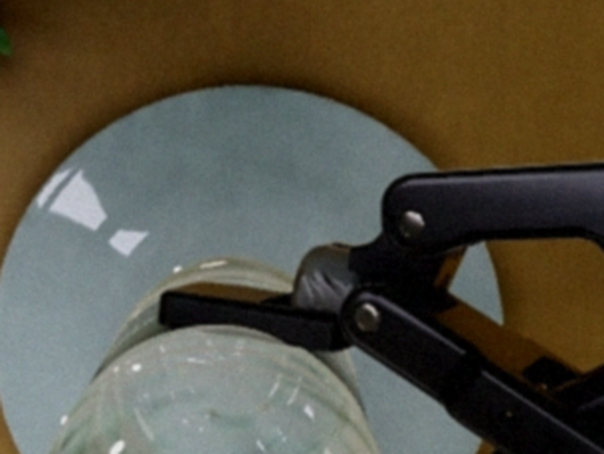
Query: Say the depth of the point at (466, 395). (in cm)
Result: Looks like 25 cm.
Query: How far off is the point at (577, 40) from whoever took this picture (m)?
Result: 0.43 m from the camera.
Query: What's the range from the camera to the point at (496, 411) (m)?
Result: 0.24 m or so.
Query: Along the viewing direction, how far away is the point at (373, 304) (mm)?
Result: 256 mm.
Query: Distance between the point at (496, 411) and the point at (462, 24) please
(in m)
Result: Roughly 0.21 m.
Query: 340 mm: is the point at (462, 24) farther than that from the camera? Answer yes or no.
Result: Yes.
